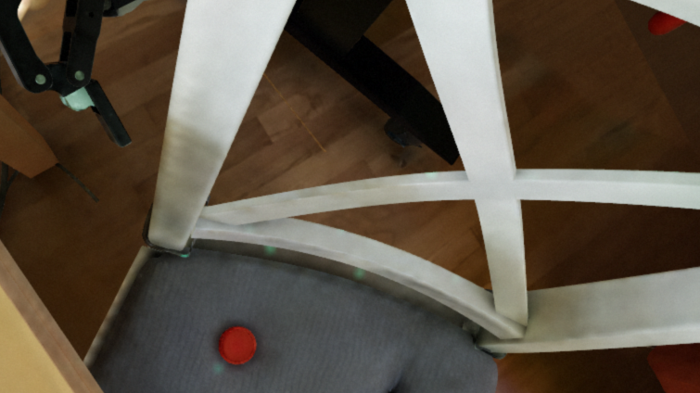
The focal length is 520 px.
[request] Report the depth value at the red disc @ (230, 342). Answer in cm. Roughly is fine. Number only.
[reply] 46
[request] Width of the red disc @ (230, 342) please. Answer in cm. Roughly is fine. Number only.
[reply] 3
